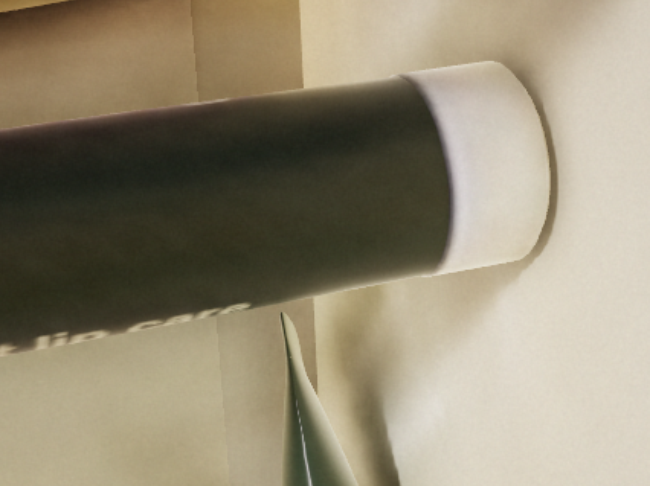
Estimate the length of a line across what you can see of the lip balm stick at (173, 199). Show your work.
True span ≈ 1.5 cm
Opposite edges: (156, 108), (196, 319)
Span in pixels = √((196 - 156)² + (319 - 108)²) = 215 px
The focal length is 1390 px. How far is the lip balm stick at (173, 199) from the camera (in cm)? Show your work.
Distance from the camera = focal length × true span / span in pixels = 1390 × 1.5 / 215 = 9.7 cm
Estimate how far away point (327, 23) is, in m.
0.144
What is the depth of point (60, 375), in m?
0.158
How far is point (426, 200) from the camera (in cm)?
9.9
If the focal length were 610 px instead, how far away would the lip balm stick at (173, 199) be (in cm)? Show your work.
Distance from the camera = focal length × true span / span in pixels = 610 × 1.5 / 215 = 4.3 cm
